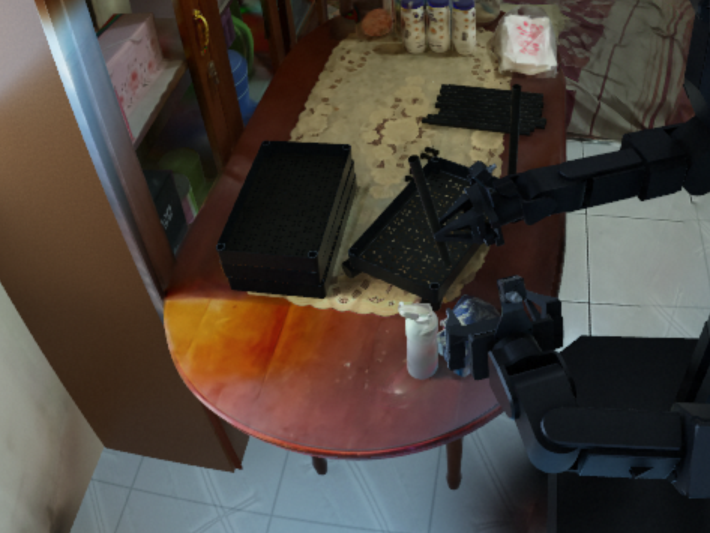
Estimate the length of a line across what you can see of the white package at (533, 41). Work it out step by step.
True size ≈ 16.9 cm
Edge pixels: (492, 41), (556, 41)
Apparent size = 556 − 492 = 64 px
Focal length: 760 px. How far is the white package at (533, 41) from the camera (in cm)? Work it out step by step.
Distance from the camera = focal length × true size / apparent size = 760 × 16.9 / 64 = 200.7 cm
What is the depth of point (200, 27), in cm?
147.1
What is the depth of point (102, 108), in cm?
111.8
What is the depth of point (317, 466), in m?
1.793
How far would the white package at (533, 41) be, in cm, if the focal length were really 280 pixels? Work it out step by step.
Distance from the camera = focal length × true size / apparent size = 280 × 16.9 / 64 = 73.9 cm
